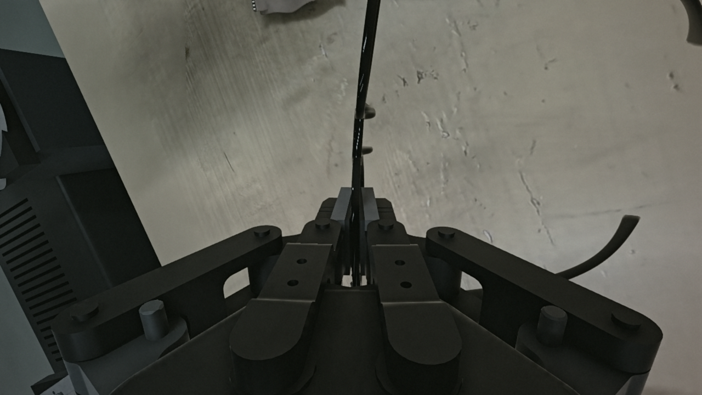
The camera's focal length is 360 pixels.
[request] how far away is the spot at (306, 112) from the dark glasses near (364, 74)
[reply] The distance is about 23.8 centimetres.
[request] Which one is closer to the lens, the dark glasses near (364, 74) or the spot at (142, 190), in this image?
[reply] It looks like the dark glasses near (364, 74) is nearer.
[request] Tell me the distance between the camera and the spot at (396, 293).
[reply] 7.5 centimetres, roughly.
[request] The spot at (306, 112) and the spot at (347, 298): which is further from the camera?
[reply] The farther one is the spot at (306, 112).
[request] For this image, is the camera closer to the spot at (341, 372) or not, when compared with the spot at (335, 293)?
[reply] yep
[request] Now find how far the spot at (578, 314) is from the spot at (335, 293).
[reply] About 5.2 centimetres apart.
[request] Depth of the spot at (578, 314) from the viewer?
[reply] The depth is 7.6 centimetres.
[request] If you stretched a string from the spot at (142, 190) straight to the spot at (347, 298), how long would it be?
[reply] Approximately 42.3 centimetres.
